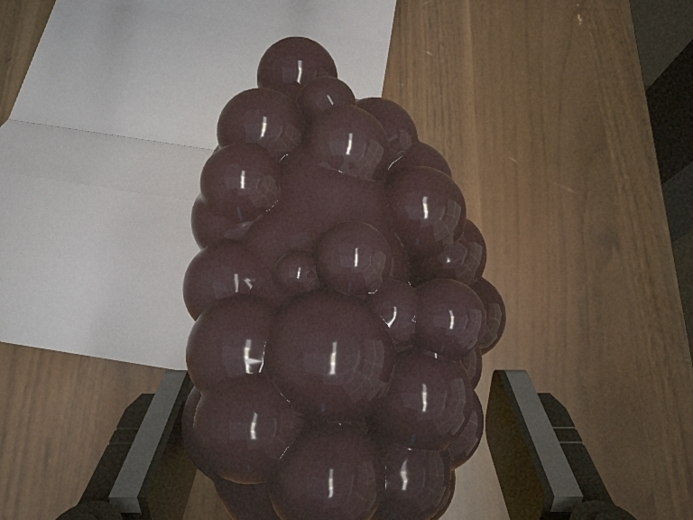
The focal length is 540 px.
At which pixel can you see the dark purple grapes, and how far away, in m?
(291, 260), 0.105 m

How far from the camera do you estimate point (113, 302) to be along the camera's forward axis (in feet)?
0.814

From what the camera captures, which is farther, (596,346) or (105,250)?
(596,346)

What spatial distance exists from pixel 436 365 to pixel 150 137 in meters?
0.272

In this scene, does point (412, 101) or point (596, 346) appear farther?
point (412, 101)

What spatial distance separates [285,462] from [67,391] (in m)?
0.230

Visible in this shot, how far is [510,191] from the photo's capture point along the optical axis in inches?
12.56

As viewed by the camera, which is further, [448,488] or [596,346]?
[596,346]

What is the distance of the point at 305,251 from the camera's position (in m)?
0.109

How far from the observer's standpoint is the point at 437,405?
0.099 metres

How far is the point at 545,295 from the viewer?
0.984 feet

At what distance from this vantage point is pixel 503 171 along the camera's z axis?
32.3 cm

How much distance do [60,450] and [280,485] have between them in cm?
22.7

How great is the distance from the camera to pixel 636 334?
0.965ft

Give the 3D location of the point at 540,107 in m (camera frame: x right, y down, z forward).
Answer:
(0.120, -0.094, 0.337)

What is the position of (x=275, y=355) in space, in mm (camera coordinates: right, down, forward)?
(-13, 17, 97)

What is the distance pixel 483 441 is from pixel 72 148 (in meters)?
0.276

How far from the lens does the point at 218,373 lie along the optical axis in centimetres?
9.8
